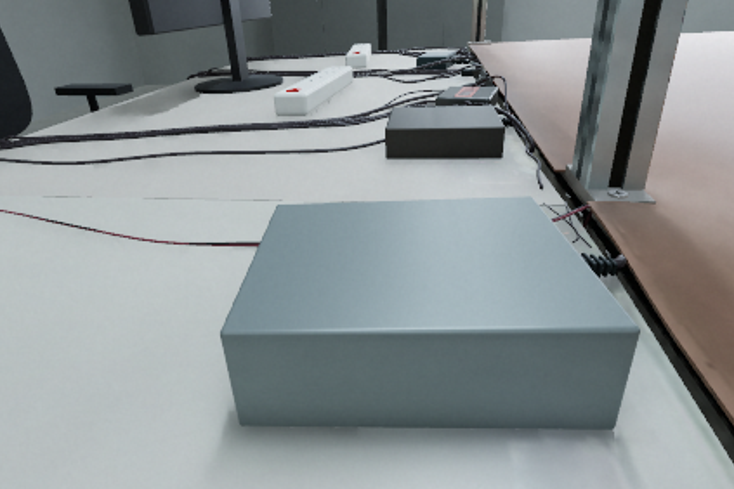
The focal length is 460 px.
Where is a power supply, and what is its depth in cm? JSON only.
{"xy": [347, 356], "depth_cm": 17.0}
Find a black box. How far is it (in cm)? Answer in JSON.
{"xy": [445, 136], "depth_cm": 47.0}
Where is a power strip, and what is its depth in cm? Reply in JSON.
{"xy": [302, 104], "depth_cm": 70.1}
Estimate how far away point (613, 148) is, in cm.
33.1
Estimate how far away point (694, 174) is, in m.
0.380
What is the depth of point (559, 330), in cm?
16.0
